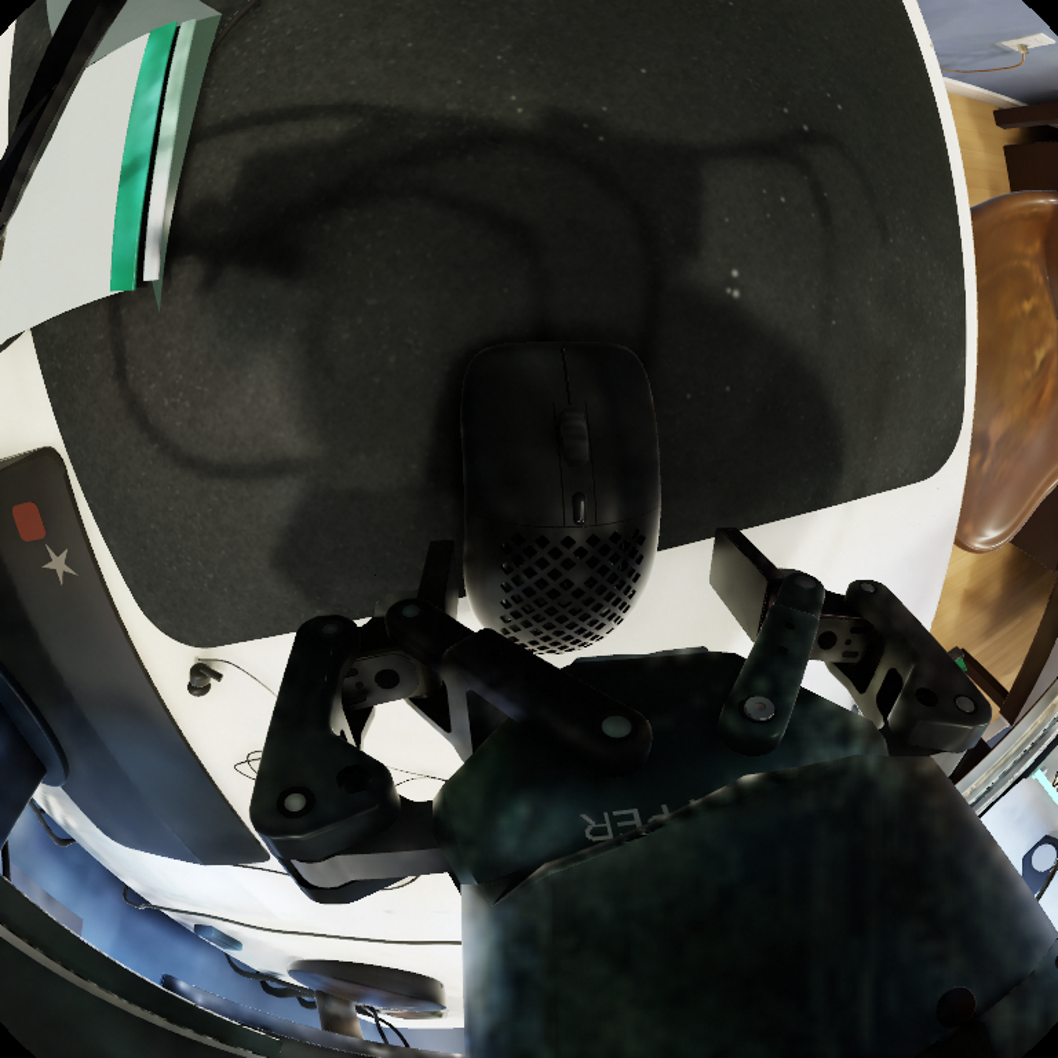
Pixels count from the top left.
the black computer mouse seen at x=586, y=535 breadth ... 6.1 cm
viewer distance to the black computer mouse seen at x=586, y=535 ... 14.2 cm
